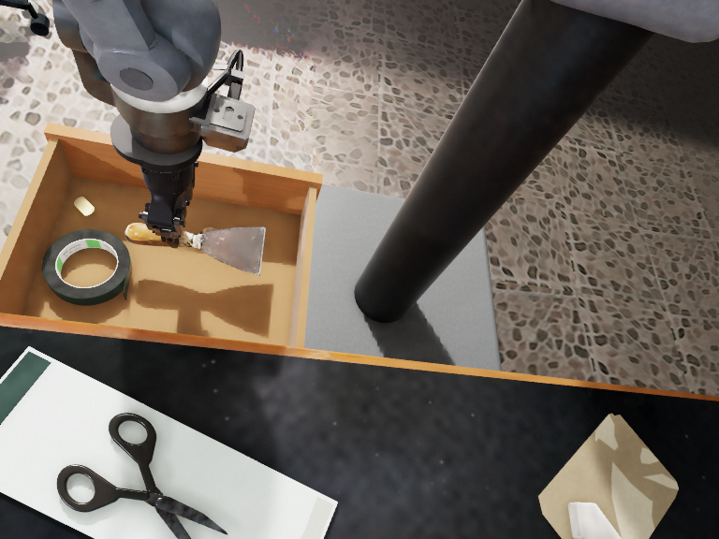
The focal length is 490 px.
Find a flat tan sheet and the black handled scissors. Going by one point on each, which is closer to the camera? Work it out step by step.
Flat tan sheet: at (639, 500), depth: about 50.4 cm
Black handled scissors: at (138, 451), depth: about 40.0 cm
Comparison: 40.0 < 50.4
Closer to the camera: black handled scissors
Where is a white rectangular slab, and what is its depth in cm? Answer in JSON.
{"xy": [48, 426], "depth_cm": 39.8}
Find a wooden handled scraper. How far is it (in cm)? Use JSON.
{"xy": [229, 250], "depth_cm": 63.5}
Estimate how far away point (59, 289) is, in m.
0.589
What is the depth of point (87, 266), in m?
0.632
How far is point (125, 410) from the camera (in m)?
0.418
